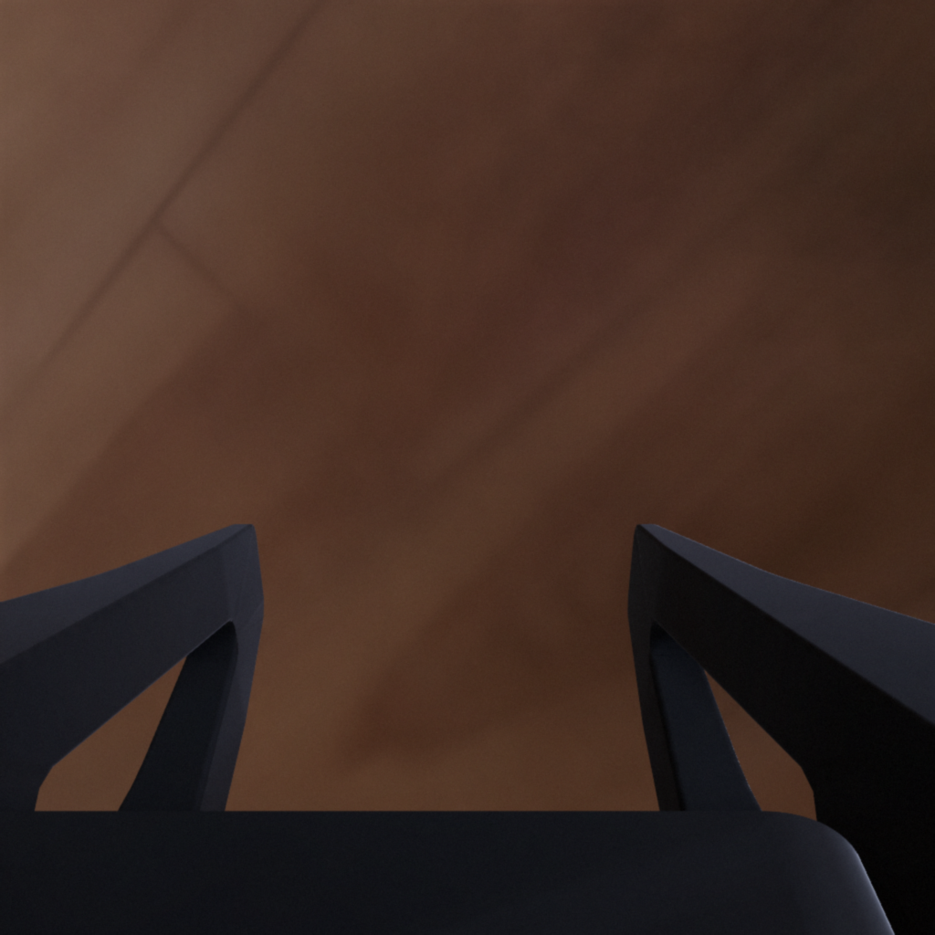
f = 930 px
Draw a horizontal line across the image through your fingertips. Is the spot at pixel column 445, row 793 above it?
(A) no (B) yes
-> A
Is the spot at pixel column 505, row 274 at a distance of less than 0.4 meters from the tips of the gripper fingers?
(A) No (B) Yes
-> B
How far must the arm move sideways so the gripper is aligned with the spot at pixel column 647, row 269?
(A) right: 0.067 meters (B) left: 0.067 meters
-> A
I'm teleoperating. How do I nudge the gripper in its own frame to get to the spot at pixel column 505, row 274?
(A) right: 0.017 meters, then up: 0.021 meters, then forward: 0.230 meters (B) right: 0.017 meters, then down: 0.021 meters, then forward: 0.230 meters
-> B
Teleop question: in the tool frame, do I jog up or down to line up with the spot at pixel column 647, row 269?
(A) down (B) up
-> A
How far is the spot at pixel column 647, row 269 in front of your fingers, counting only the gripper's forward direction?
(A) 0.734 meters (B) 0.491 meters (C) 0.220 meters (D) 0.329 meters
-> C
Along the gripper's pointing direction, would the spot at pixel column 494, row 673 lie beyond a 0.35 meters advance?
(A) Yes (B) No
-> B
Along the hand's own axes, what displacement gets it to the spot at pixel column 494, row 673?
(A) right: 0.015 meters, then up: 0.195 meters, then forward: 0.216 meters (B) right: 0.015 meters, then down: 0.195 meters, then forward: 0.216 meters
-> B
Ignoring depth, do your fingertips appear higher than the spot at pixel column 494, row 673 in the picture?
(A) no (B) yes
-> B
